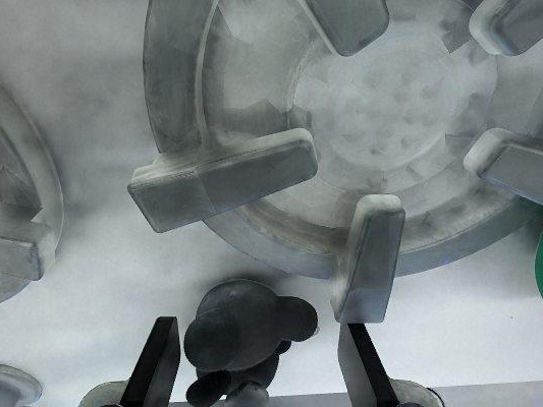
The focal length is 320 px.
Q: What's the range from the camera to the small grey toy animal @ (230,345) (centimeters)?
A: Estimated at 10.7 centimeters.
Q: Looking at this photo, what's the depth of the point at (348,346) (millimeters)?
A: It's roughly 114 millimeters from the lens.
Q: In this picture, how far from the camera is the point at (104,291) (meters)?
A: Around 0.140 meters.
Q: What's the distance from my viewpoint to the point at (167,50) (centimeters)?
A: It's about 7.6 centimeters away.
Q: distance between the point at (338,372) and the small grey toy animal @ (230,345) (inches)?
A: Around 4.1 inches, point to point.
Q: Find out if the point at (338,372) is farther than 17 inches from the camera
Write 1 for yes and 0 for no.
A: 0
